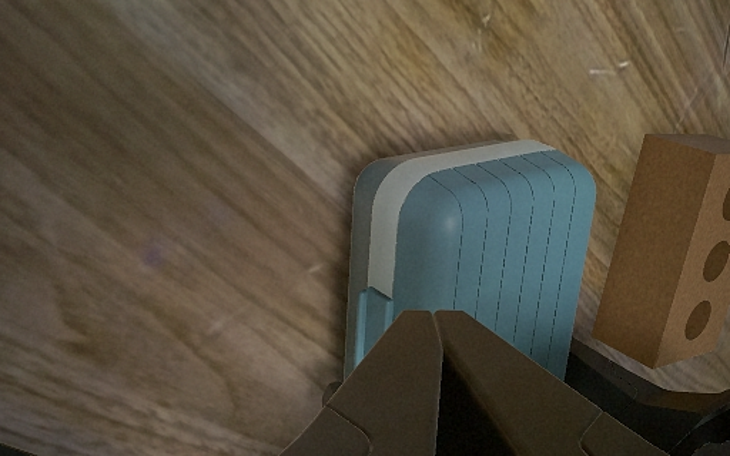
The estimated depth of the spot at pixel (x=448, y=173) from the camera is 23cm.
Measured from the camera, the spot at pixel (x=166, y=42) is 20cm away.
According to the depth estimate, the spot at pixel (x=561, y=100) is 30cm from the camera.
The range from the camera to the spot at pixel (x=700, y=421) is 26cm.
